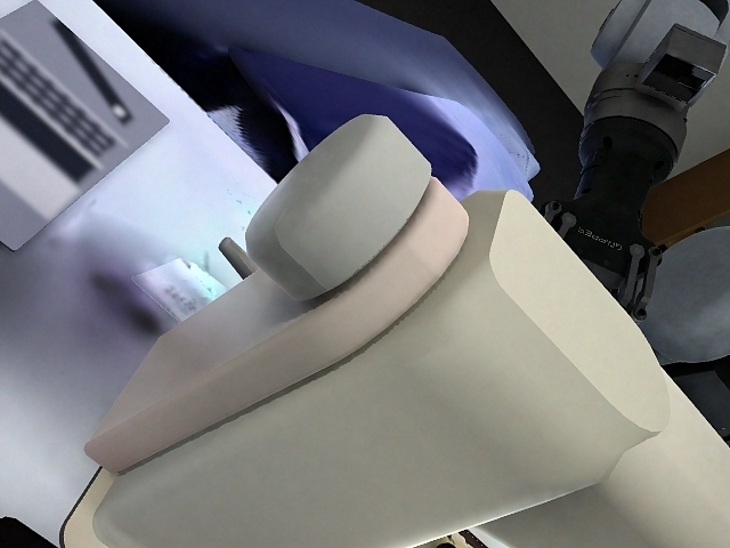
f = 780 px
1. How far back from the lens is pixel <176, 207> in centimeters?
53.4 cm
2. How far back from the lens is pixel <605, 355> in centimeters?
32.1 cm
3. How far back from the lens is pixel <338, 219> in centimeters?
28.2 cm
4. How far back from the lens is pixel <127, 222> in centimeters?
50.1 cm
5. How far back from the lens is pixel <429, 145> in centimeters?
69.9 cm
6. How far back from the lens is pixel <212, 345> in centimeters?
37.6 cm
